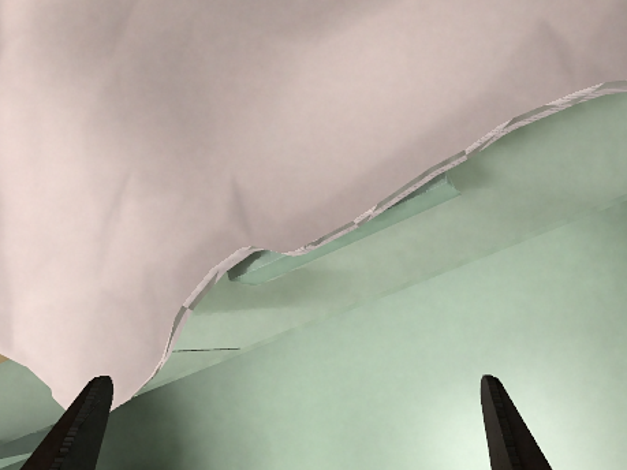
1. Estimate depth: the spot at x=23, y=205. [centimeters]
~31.7 cm
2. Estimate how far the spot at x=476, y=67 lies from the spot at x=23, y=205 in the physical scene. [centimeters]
~25.6 cm
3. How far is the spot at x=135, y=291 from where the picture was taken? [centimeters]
~27.4 cm
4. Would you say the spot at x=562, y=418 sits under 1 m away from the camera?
yes
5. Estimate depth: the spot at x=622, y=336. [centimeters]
~65.4 cm
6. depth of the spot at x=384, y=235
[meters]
~0.368 m
